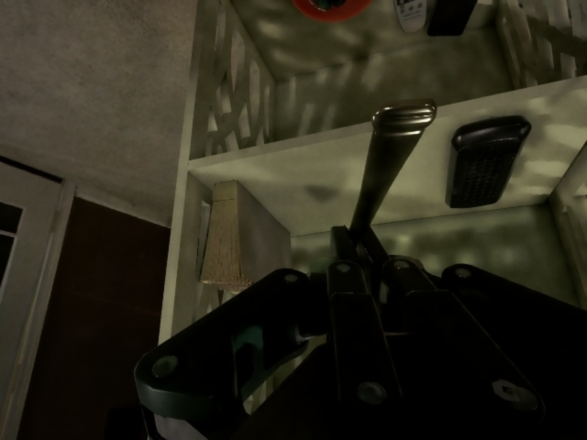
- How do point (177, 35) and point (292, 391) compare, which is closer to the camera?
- Point (292, 391).
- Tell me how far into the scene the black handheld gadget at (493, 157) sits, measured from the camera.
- 12.4 inches.
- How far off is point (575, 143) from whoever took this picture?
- 13.2 inches.
